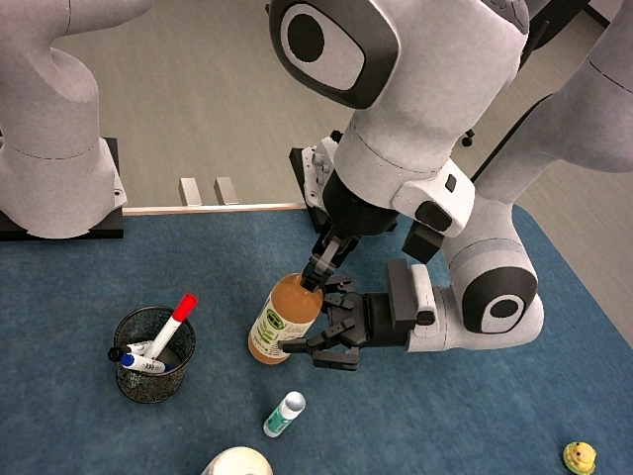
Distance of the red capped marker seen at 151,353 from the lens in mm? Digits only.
559
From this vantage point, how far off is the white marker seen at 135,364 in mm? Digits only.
476
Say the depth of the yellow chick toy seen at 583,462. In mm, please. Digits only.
707
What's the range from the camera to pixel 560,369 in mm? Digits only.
855
